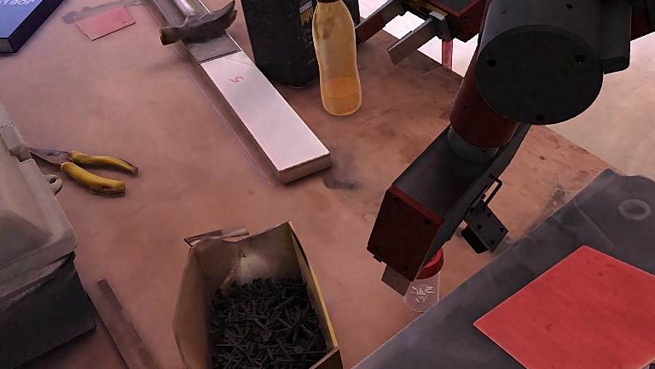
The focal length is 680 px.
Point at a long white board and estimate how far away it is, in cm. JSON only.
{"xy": [284, 139], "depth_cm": 81.5}
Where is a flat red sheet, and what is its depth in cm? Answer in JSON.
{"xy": [616, 325], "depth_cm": 39.2}
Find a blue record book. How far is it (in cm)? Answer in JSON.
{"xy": [20, 16], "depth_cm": 110.3}
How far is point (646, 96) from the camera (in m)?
2.321
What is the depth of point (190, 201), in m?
0.772
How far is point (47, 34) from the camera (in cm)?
111.3
